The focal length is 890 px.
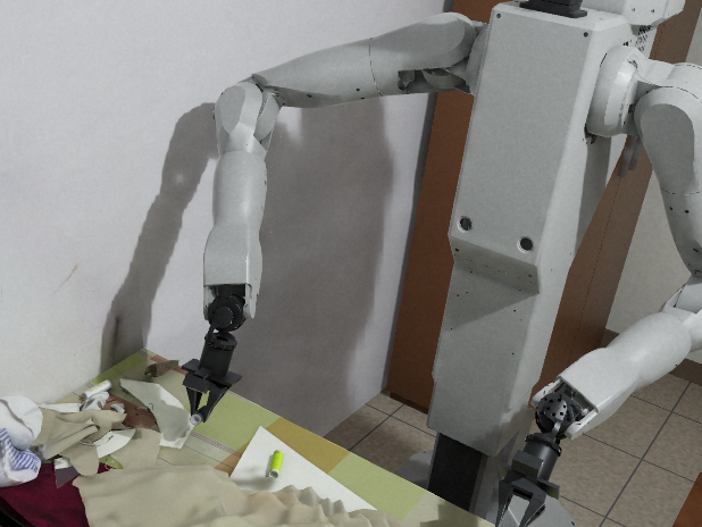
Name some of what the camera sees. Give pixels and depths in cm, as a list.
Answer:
- maroon cloth (68, 521): 145.6 cm
- crumpled beige fabric scrap (80, 437): 162.0 cm

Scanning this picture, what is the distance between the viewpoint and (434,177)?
9.539 ft

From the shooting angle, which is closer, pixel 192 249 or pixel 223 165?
pixel 223 165

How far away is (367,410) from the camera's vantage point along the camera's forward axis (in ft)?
10.528

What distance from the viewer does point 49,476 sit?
1.556 meters

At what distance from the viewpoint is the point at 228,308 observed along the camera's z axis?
5.276 ft

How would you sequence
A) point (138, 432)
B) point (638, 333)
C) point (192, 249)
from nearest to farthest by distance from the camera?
point (638, 333)
point (138, 432)
point (192, 249)

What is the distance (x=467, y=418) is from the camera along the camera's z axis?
1.851 metres

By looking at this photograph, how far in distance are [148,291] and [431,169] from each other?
47.95 inches

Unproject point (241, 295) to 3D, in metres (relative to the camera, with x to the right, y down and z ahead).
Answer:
(-0.209, 0.062, 1.690)

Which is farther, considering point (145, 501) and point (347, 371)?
point (347, 371)

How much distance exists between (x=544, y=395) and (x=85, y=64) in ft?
3.264

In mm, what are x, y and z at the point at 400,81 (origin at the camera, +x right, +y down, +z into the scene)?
(94, -347, 1725)

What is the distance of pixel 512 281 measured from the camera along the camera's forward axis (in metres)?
1.691

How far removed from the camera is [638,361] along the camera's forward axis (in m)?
1.560

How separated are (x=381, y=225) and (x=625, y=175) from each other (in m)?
0.840

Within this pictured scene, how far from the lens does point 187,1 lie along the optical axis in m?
1.808

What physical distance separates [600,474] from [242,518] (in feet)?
6.165
